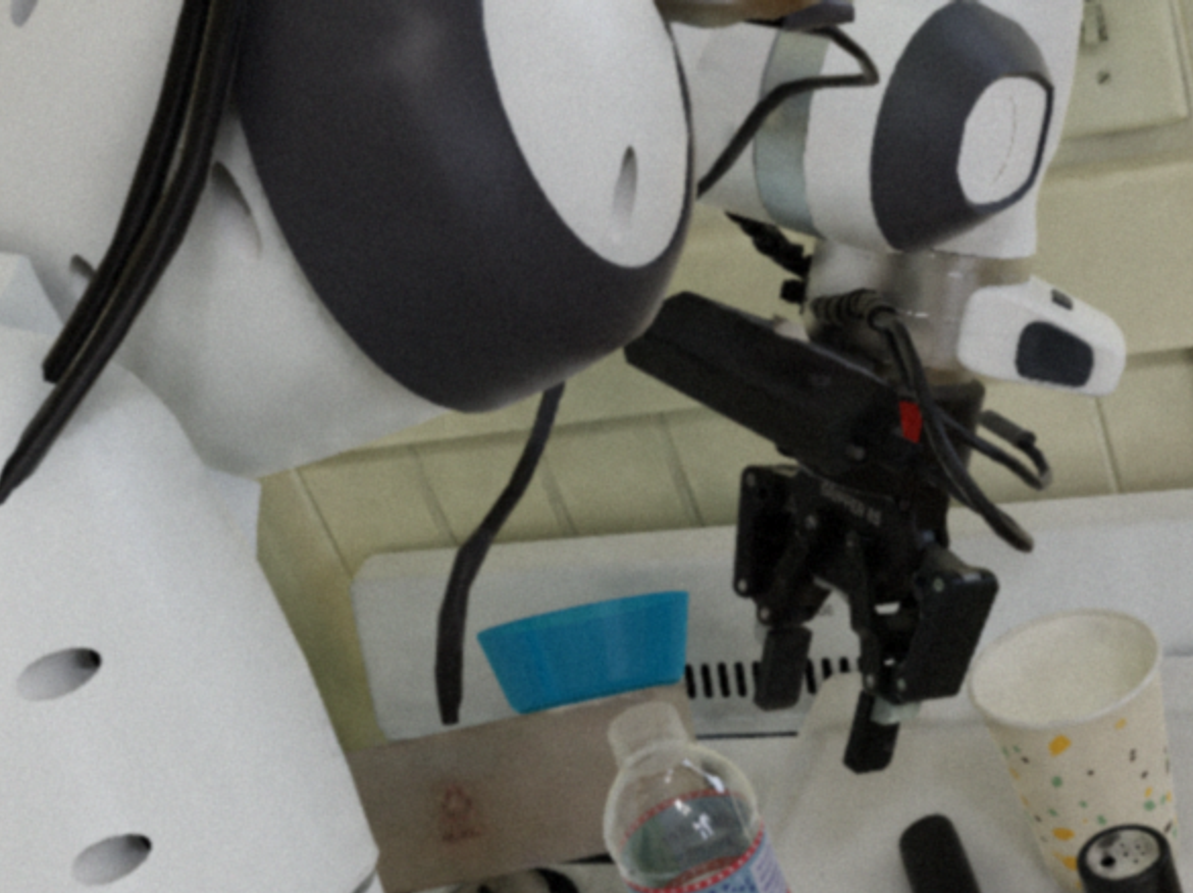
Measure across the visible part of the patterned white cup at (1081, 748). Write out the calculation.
Physical span ≈ 7.2 cm
Opposite edges: (1009, 776), (1163, 717)
Span in pixels = √((1163 − 1009)² + (776 − 717)²) = 165 px
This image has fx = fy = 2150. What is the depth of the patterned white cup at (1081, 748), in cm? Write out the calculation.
Distance = focal length × physical span ÷ span in pixels = 2150 × 7.2 ÷ 165 = 93.8 cm
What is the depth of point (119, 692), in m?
0.321
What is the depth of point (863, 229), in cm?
74.3
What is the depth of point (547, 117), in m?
0.352
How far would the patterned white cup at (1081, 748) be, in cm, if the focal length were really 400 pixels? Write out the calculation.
Distance = focal length × physical span ÷ span in pixels = 400 × 7.2 ÷ 165 = 17.5 cm
